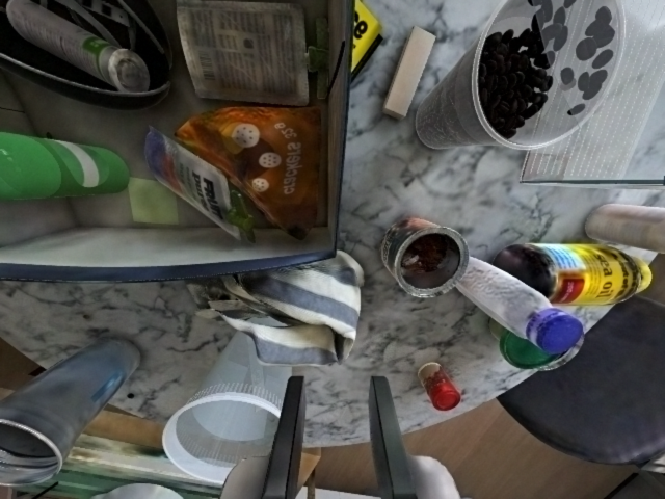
Could you estimate how far the translucent cup @ column 577, row 74 is from the camera? -> 136 mm
How much distance separates the camera from the open container @ column 445, row 283? -> 251 mm
The grey cup @ column 61, row 391 — depth? -> 228 mm
Depth of the spot at column 637, row 312 minus depth of the orange snack bag @ column 275, row 162? -> 297 mm
which of the pouch @ column 234, row 38 and the spot at column 373, row 415 does the camera see from farther away -> The pouch @ column 234, row 38
Guess how far the spot at column 534, row 218 is from the lens. -> 297 mm
